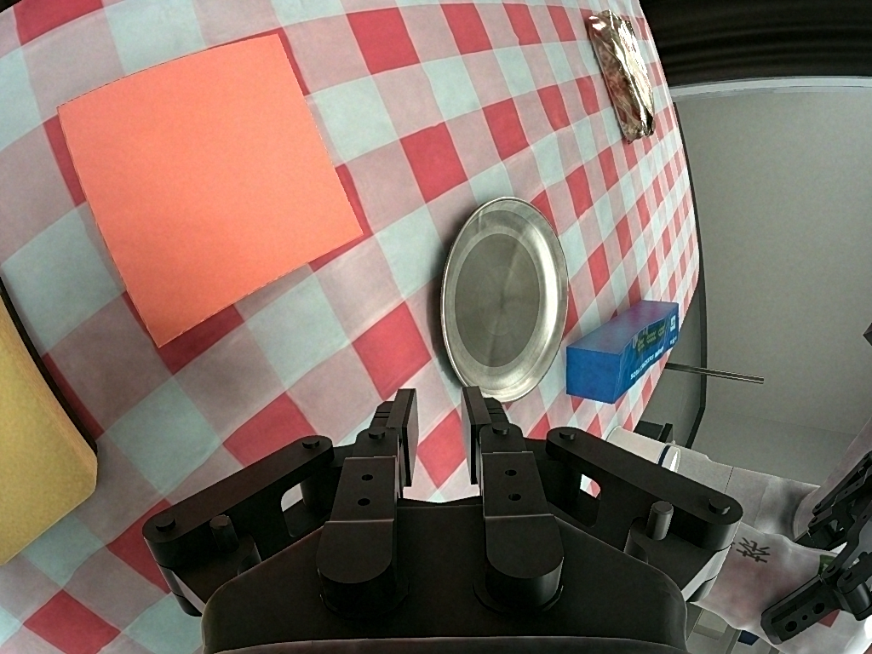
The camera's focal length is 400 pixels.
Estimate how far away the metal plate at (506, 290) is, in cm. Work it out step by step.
Actual size ~ 14.0 cm
Edges: (504, 195), (504, 404)
Apparent size = 404 - 195 = 209 px
Depth = focal length * actual size / apparent size = 400 * 14.0 / 209 = 26.8 cm
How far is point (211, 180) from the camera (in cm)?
9.0
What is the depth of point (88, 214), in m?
0.11
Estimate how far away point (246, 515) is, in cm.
7.9
